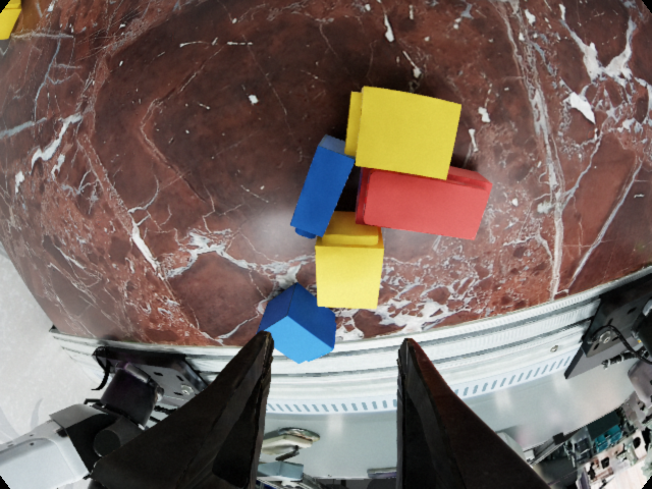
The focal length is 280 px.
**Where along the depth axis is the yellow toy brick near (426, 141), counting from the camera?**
around 96 mm

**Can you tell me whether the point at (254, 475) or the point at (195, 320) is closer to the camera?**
the point at (254, 475)

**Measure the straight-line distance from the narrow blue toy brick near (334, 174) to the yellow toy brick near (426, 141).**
around 39 mm

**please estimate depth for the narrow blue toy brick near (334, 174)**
around 108 mm

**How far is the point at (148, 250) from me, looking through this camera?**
around 180 mm

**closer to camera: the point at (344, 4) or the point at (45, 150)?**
the point at (344, 4)

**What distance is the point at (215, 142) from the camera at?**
around 135 mm

